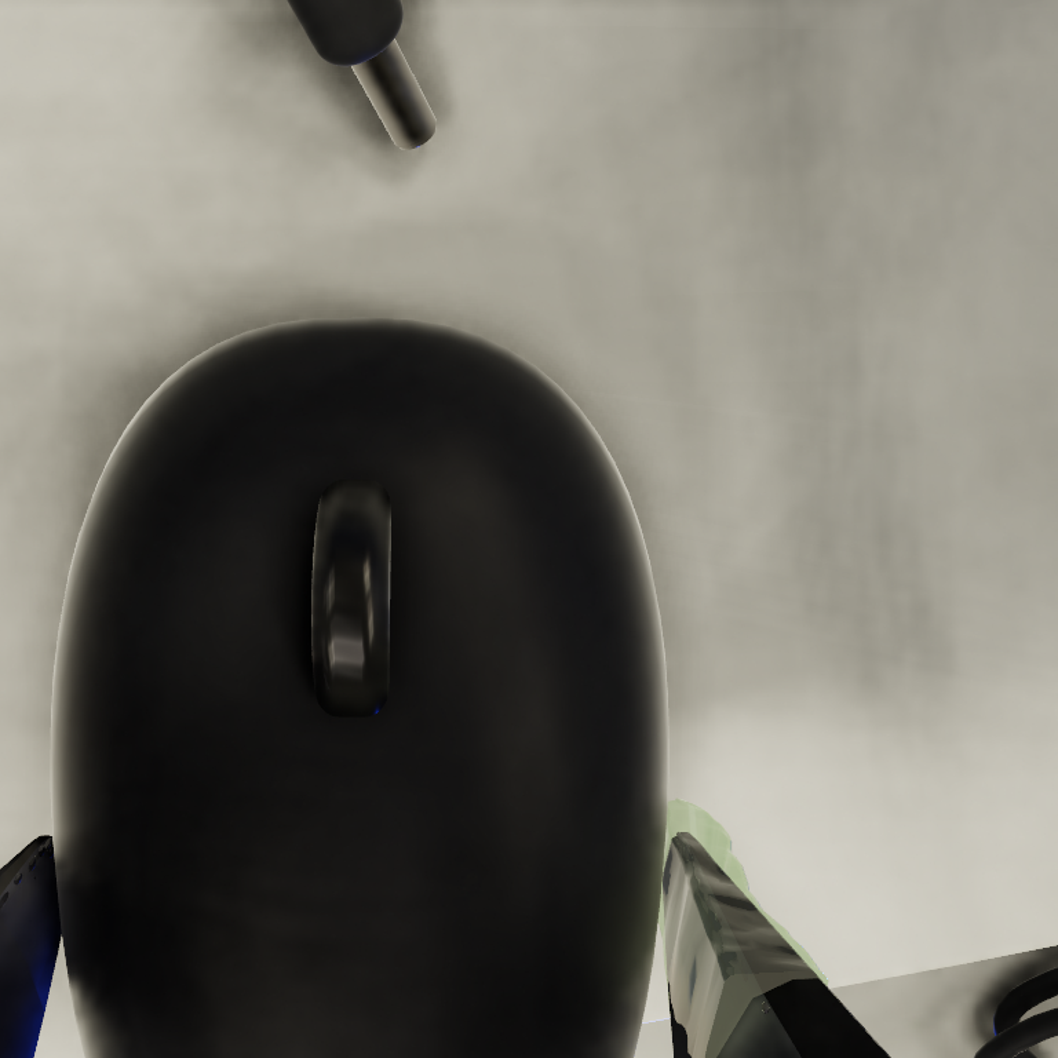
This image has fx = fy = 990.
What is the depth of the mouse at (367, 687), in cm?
8.9
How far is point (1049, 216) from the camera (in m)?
0.11
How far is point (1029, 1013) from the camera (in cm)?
21.0
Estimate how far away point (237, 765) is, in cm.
8.1
